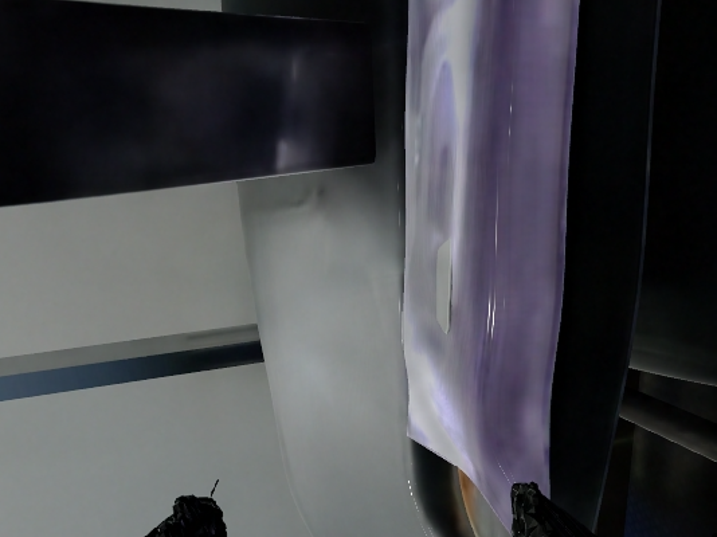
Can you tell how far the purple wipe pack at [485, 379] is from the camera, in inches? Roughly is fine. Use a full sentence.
The z-distance from the camera to the purple wipe pack at [485, 379] is 7 inches.
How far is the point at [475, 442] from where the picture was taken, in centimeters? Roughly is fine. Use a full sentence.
The distance from the camera to the point at [475, 442] is 19 centimeters.
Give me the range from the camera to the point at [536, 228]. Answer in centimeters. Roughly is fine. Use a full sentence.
From the lens, the point at [536, 228] is about 16 centimeters away.
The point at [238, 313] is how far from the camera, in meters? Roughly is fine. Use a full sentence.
The distance between the lens and the point at [238, 313] is 1.23 meters.
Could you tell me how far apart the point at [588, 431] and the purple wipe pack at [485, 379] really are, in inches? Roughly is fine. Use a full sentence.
In the real scene, the point at [588, 431] and the purple wipe pack at [485, 379] are separated by 2 inches, point to point.
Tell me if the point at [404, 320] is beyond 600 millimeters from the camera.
no
